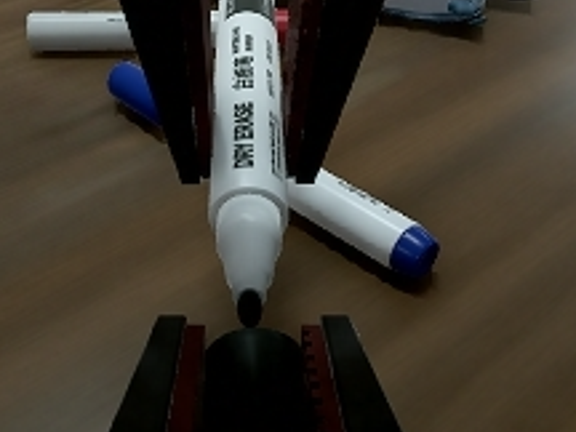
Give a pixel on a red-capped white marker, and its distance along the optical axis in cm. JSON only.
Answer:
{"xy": [46, 38], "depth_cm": 33.7}

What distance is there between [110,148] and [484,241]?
0.449ft

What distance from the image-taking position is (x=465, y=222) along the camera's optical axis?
26.0 cm

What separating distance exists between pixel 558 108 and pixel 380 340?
0.498 feet

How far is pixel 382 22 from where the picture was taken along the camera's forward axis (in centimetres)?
37.8

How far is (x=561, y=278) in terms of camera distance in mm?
240

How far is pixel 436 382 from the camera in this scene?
207 mm

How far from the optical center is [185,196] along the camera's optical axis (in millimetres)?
267

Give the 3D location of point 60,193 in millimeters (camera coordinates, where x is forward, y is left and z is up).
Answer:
(266, 78, 8)

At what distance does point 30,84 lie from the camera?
0.324 m

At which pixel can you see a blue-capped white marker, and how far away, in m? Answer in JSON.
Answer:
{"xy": [420, 252], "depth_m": 0.227}

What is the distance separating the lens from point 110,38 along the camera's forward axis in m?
0.339

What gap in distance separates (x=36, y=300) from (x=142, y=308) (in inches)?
1.25

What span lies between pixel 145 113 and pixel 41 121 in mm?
43

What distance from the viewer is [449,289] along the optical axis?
9.24 inches

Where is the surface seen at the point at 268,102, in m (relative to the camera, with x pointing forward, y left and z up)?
(0.178, 0.005, 0.025)
